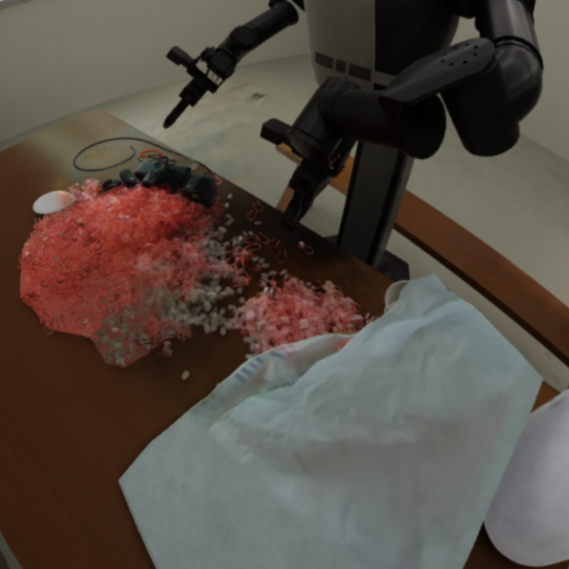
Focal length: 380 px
For this image, is the pale blue sack at <366, 519> less than 100 cm away from the camera? (yes/no)
Yes
For this image, is the black charger at <206, 189> less than 50 cm away from the camera? (yes/no)
No
For this image, is point <323, 454> less than 20 cm away from the camera? (yes/no)
No
For this image, is point <490, 421> less than 60 cm away from the camera? (yes/no)
Yes
For this image, is point <444, 120> less than 20 cm away from the camera? (yes/no)
No
For this image, is point <195, 228> less than 190 cm away from the camera? (yes/no)
Yes
